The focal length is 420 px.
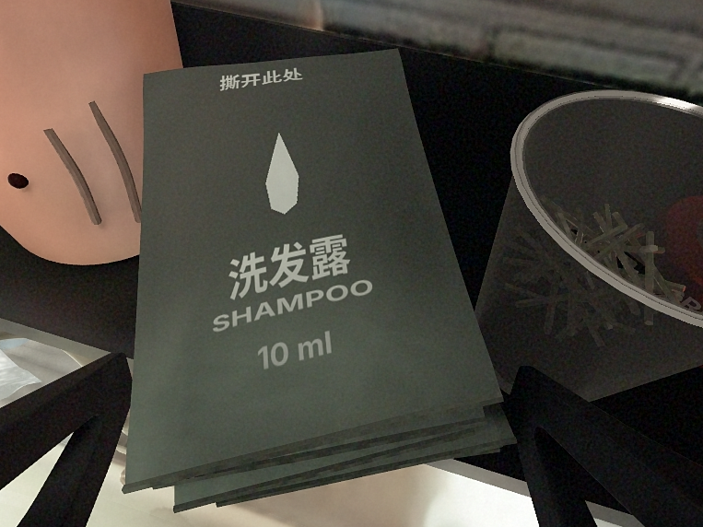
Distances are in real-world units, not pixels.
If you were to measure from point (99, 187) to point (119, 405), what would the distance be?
0.205ft

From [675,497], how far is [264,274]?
73 millimetres

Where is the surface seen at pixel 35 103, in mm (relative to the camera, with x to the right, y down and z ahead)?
(-73, -37, 98)

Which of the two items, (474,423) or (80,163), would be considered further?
(80,163)

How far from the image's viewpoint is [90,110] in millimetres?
105

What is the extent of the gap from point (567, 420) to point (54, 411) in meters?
0.10

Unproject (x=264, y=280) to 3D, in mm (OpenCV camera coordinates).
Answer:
(-16, 3, 78)

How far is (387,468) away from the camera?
96 mm

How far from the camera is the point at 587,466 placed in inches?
3.16

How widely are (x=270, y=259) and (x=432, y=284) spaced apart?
0.03 metres

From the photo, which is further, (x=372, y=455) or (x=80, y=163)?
(x=80, y=163)

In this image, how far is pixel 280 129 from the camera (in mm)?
93

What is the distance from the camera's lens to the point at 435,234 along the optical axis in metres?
0.08

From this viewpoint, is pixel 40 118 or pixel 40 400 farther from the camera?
pixel 40 118

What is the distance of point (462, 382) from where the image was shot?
0.220ft

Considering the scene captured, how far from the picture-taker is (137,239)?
0.476 feet

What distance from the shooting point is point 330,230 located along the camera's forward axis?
80 millimetres
